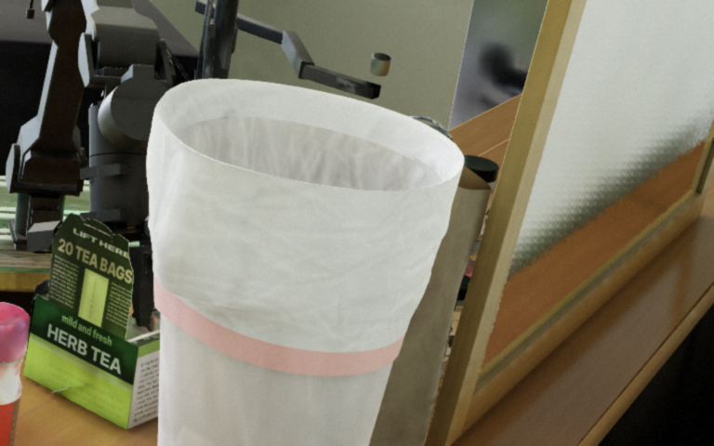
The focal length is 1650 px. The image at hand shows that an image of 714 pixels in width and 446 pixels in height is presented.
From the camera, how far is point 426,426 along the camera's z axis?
1.463 metres

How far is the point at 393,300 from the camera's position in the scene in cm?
122.9

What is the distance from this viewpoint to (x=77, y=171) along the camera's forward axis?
1920 millimetres

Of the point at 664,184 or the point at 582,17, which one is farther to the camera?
the point at 664,184

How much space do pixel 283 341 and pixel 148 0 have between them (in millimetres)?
1467

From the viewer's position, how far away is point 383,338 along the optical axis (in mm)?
1249

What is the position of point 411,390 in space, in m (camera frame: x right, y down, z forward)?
(0.047, 0.145, 1.420)

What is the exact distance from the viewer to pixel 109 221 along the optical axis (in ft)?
4.865

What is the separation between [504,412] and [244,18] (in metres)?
0.999

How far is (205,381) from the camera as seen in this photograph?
1246 millimetres

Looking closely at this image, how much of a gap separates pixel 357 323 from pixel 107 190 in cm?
36.3

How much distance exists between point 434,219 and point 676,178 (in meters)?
0.944

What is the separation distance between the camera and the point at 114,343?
144.8 cm

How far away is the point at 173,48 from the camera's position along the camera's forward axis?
92.31 inches

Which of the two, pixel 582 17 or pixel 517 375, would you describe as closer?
pixel 582 17

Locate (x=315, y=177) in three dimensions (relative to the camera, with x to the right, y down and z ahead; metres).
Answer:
(-0.034, -0.038, 1.374)

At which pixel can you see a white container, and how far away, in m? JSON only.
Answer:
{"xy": [255, 199], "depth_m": 1.157}

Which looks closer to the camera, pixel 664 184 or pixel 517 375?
pixel 517 375
